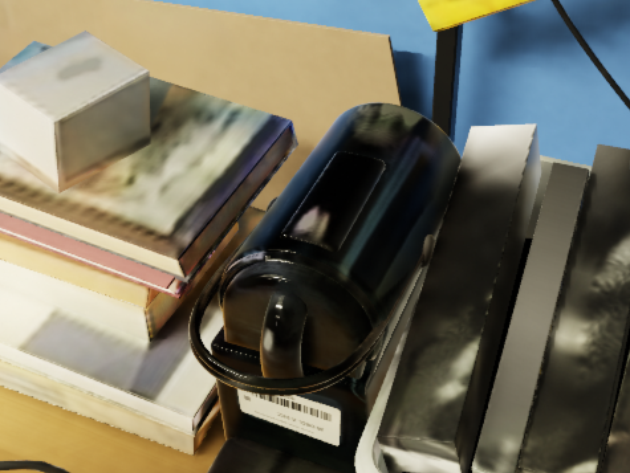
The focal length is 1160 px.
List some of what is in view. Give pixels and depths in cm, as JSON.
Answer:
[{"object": "white small box", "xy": [57, 123], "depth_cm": 77.7}]

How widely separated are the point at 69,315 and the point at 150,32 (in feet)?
1.480

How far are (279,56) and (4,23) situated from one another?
34.7 centimetres

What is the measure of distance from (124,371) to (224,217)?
13.2cm

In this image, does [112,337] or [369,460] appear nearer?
[369,460]

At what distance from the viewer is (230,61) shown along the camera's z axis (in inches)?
47.52

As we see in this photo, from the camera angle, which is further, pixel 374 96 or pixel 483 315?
pixel 374 96

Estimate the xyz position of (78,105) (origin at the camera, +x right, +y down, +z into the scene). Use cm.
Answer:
(-16.1, -8.9, 78.7)

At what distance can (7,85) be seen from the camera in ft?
2.627

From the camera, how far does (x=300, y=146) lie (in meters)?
1.242

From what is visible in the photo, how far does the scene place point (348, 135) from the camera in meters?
0.775

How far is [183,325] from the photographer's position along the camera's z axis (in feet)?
2.850

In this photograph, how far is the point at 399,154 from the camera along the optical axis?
76.5cm

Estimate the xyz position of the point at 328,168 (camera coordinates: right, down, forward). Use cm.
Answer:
(0.8, -4.3, 74.0)

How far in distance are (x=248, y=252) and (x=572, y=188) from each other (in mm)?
229

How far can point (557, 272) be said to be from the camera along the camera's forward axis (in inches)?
29.25

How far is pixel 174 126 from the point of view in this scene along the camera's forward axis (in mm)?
874
